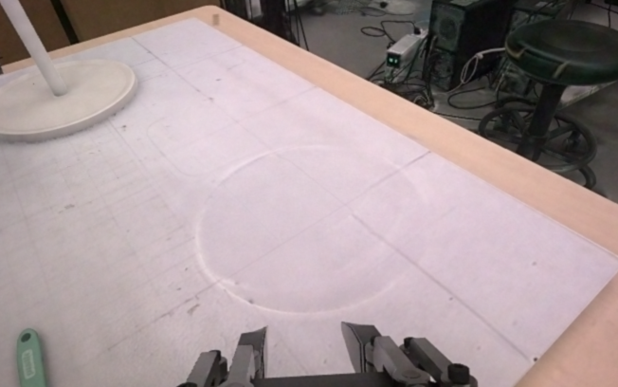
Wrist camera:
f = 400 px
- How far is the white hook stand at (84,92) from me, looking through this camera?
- 56.7 centimetres
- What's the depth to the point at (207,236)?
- 36.9 centimetres
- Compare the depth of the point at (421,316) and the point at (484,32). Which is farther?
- The point at (484,32)
